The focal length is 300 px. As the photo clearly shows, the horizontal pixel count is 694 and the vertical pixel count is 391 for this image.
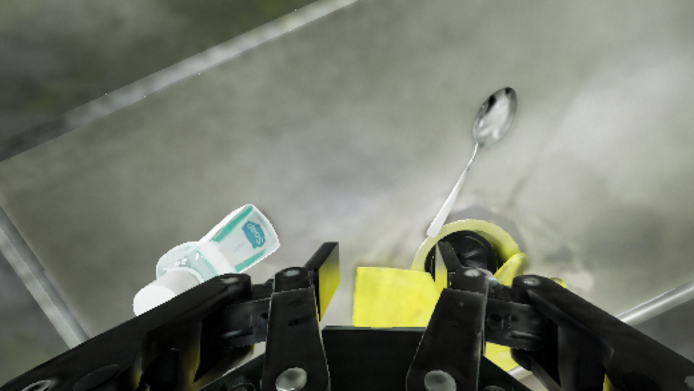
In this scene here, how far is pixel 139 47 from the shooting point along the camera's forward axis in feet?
0.739

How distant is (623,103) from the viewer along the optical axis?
0.238m

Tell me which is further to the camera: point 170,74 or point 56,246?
point 56,246

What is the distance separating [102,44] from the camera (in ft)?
0.689

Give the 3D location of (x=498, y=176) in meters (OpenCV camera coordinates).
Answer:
(0.150, -0.018, 0.267)

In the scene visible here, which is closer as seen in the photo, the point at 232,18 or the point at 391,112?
the point at 232,18

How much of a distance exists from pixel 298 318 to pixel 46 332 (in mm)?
340

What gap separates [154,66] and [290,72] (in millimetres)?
98

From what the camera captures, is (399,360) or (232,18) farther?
(232,18)

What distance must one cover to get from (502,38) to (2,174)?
1.446 ft

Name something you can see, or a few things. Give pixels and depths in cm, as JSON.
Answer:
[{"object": "metal spoon", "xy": [497, 120], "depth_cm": 24.7}, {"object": "bottle", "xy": [210, 254], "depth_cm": 20.7}]

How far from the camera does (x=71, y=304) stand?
1.060 feet

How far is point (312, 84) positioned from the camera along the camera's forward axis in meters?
0.265

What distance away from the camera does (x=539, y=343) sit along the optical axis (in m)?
0.088

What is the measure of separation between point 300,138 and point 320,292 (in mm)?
179

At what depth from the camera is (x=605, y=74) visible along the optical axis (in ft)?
0.774

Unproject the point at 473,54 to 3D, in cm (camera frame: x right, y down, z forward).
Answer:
(11.6, -12.6, 24.6)

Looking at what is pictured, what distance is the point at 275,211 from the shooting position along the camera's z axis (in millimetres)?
293
